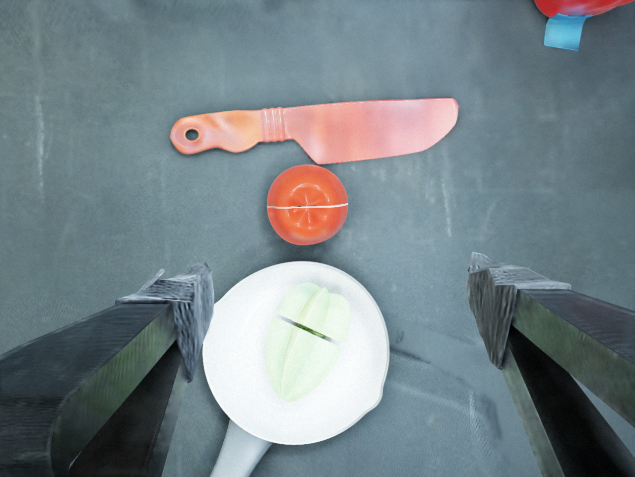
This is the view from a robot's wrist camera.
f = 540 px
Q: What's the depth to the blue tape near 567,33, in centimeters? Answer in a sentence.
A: From the lens, the blue tape near 567,33 is about 37.9 cm away.
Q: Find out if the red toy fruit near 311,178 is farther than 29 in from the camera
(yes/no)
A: no
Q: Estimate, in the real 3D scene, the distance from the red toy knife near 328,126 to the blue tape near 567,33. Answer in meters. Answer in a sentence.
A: The direct distance between the red toy knife near 328,126 and the blue tape near 567,33 works out to 0.179 m.
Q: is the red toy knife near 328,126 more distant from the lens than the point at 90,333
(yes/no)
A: yes
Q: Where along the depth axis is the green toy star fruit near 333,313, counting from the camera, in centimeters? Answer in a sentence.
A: Along the camera's viewing axis, the green toy star fruit near 333,313 is 35.3 cm out.
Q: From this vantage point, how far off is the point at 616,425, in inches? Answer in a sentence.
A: The range from the camera to the point at 616,425 is 15.2 in.
